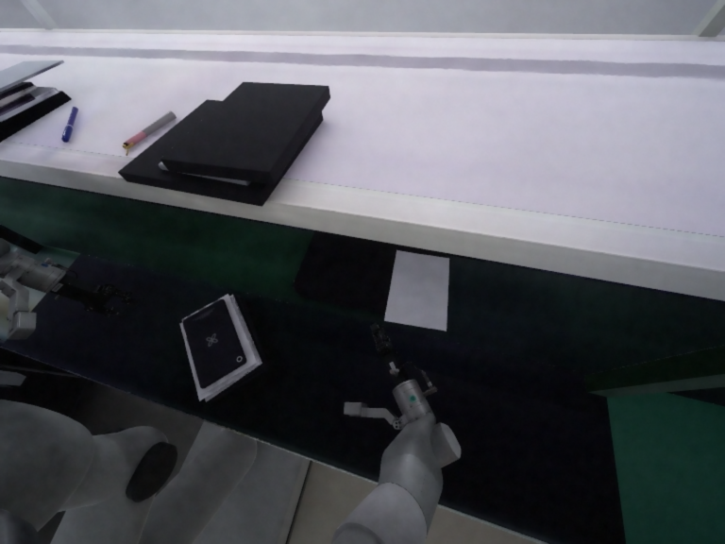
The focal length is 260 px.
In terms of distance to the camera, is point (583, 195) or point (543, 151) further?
point (543, 151)

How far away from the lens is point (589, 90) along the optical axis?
47.5 cm

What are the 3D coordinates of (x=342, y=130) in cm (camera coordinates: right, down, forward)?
(-3.6, -25.0, 45.7)

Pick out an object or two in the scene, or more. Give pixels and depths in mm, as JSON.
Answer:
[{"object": "white rectangular sheet", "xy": [421, 283], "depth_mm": 736}, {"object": "small tablet", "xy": [222, 353], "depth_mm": 663}]

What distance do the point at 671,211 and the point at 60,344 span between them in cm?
145.0

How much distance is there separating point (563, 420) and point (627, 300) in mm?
414

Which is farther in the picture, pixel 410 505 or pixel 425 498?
pixel 425 498

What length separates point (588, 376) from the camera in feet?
2.064

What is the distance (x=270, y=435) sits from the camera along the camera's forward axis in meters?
0.646

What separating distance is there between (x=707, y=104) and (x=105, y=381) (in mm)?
1479

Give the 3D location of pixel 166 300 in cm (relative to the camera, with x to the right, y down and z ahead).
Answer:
(-64.7, 9.5, 85.1)

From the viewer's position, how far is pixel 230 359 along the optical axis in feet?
2.147

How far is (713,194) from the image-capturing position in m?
0.324

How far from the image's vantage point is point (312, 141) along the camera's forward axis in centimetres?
44.6

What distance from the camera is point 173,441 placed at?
132.8 centimetres

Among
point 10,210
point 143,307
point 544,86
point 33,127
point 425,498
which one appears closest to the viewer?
point 425,498

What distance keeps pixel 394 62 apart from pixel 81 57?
36.58 inches

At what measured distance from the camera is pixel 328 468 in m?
1.221
